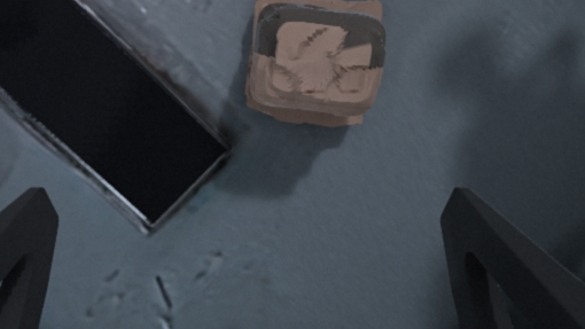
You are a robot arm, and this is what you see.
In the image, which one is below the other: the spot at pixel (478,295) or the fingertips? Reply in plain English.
In the image, the spot at pixel (478,295) is below the fingertips.
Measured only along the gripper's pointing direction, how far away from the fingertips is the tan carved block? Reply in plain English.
86mm or so.
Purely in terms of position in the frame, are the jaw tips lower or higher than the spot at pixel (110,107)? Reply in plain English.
The jaw tips are lower in the frame.
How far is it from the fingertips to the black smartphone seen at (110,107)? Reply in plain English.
The black smartphone is 184mm away.
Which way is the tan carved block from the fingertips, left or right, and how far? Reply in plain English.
Something like 17mm right.
